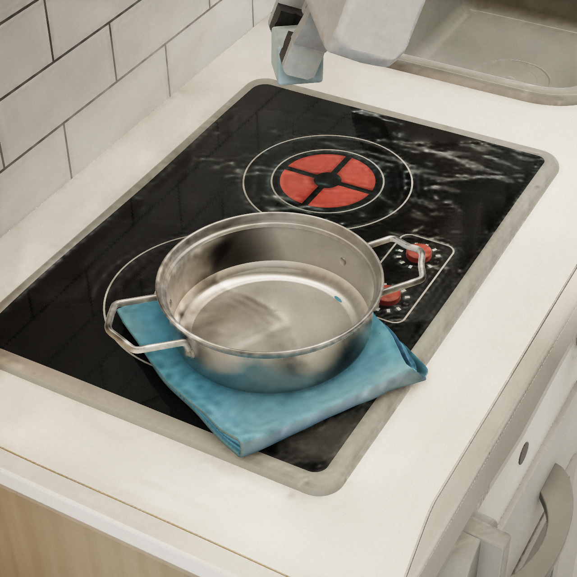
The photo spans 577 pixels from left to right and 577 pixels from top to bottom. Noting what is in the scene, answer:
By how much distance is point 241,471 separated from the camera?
524 mm

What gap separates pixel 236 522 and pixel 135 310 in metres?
0.127

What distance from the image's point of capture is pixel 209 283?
1.955 feet

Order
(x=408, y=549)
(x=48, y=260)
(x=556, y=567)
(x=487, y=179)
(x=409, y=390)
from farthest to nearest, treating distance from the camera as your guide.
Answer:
(x=556, y=567), (x=487, y=179), (x=48, y=260), (x=409, y=390), (x=408, y=549)

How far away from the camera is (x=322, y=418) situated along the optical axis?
20.98 inches

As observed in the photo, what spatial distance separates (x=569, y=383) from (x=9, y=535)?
0.315 metres

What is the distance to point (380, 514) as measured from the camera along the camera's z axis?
50.5 centimetres

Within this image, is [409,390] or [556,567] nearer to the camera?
[409,390]

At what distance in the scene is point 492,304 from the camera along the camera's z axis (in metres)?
0.604

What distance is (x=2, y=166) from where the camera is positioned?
63.7 cm

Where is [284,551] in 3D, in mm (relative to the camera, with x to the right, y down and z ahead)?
(-2, 102, 491)

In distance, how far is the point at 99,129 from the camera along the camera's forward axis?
0.705m

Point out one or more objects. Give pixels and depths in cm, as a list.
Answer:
- silver metal pot (288,313): 58.1 cm

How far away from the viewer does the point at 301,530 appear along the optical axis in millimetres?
499

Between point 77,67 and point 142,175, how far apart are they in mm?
68

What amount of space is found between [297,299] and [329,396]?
0.223 ft

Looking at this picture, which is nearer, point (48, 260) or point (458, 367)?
point (458, 367)

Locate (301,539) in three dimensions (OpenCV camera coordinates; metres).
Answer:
(0.005, 0.099, 0.496)
